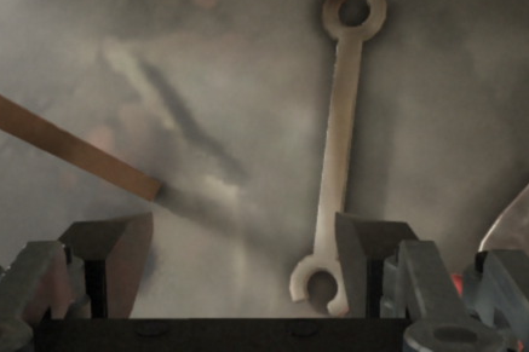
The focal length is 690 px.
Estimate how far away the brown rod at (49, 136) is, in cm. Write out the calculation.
Real span ≈ 1.3 cm
Edges: (43, 149), (56, 125)
Span in pixels = √((56 - 43)² + (149 - 125)²) = 27 px
Depth = focal length × real span / span in pixels = 690 × 1.3 / 27 = 33.2 cm
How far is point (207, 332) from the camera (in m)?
0.09
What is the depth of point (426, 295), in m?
0.09
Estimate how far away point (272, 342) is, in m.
0.09
